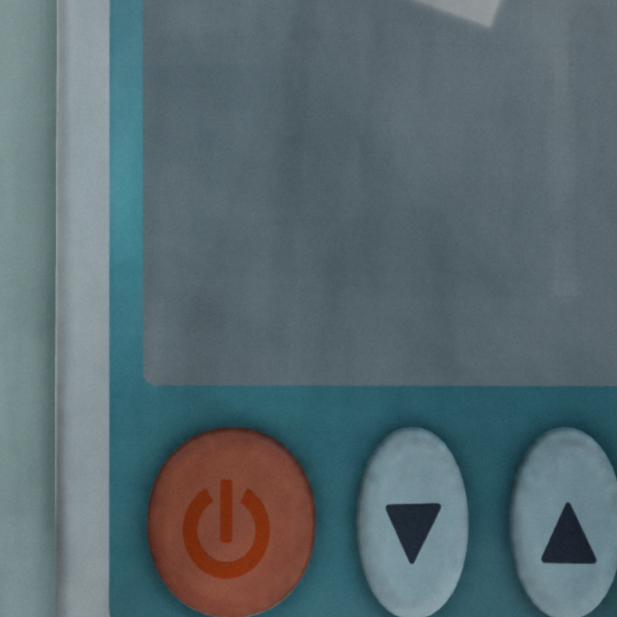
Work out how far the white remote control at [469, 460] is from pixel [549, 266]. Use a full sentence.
The white remote control at [469, 460] and pixel [549, 266] are 1.8 cm apart.

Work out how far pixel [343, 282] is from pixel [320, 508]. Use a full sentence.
Pixel [343, 282] and pixel [320, 508] are 1.9 cm apart.

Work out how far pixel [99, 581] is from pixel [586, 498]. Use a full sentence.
Pixel [99, 581] and pixel [586, 498] are 4.1 cm apart.

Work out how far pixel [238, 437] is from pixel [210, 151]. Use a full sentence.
Pixel [238, 437] and pixel [210, 151] are 2.4 cm apart.

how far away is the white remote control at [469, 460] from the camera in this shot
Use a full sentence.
The white remote control at [469, 460] has a depth from the camera of 7.4 cm.

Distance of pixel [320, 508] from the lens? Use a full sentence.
The distance from the camera to pixel [320, 508] is 7.5 cm.

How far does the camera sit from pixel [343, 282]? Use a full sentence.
Along the camera's viewing axis, pixel [343, 282] is 7.3 cm out.

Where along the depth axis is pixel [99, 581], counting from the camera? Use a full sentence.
From the viewpoint of this photo, pixel [99, 581] is 7.6 cm away.

